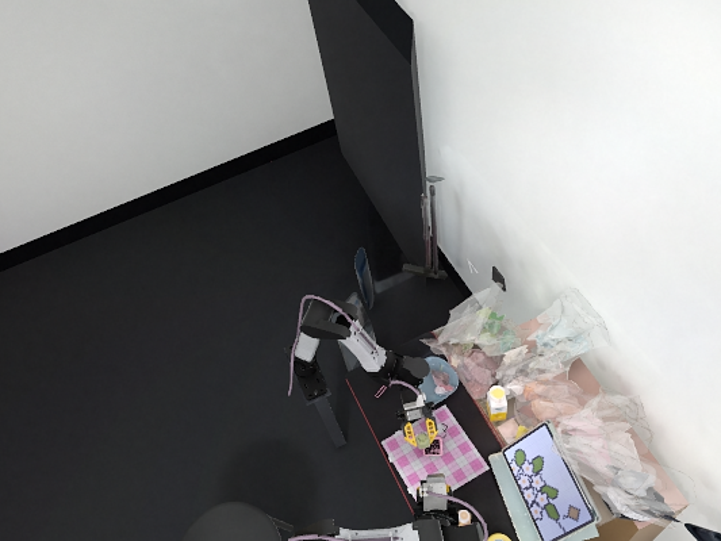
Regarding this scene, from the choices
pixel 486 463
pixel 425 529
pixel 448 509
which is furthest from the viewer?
pixel 486 463

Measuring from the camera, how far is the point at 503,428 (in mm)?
1735

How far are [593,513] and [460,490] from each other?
13.20 inches

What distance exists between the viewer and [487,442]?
5.628ft

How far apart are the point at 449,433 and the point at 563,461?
320 millimetres

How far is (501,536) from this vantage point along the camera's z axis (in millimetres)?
1530

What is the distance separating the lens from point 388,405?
5.961ft

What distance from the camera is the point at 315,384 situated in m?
1.870

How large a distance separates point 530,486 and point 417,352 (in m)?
0.499

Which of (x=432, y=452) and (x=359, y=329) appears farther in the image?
(x=432, y=452)

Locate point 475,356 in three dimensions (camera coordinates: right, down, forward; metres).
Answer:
(0.328, 0.246, 1.806)

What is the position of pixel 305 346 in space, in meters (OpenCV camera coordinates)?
(-0.151, 0.210, 1.712)

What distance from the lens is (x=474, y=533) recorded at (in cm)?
133.5

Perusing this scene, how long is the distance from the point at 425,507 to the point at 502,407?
0.376 meters

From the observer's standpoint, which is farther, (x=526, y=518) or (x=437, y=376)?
(x=437, y=376)

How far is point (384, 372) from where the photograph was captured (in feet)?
5.467

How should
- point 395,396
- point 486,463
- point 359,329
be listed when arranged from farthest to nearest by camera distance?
point 395,396 → point 486,463 → point 359,329

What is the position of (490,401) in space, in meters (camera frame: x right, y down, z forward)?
(0.344, 0.347, 1.679)

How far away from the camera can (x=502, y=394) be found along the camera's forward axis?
5.406 feet

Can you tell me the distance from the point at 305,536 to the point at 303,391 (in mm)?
627

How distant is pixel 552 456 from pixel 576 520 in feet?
0.493

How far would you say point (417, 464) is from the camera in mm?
1703

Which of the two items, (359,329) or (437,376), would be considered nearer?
(359,329)
